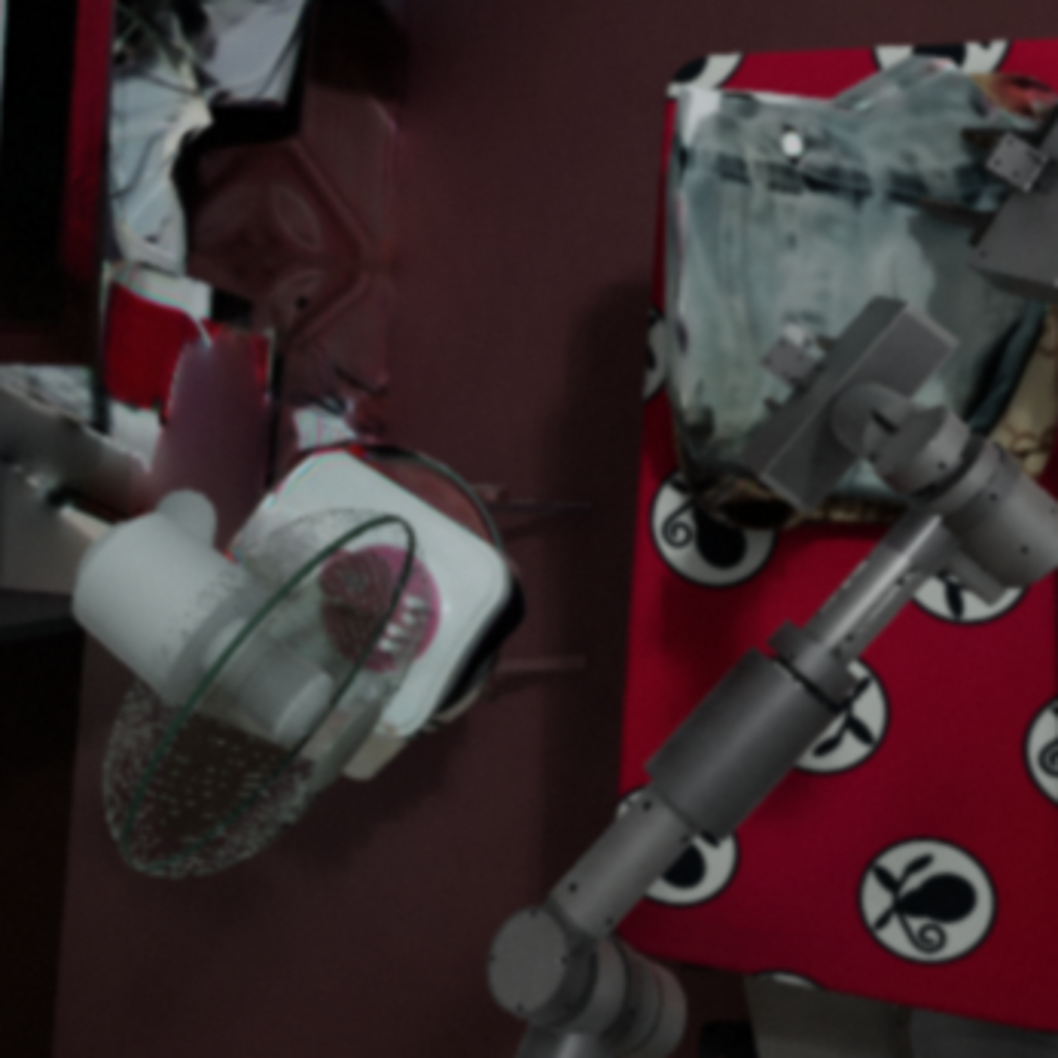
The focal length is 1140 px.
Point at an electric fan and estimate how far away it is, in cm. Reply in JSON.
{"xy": [272, 666], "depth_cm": 83.5}
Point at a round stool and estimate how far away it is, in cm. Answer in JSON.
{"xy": [449, 492], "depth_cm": 124.3}
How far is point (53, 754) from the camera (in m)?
1.86
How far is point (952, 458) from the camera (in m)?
0.60
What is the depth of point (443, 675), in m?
1.22
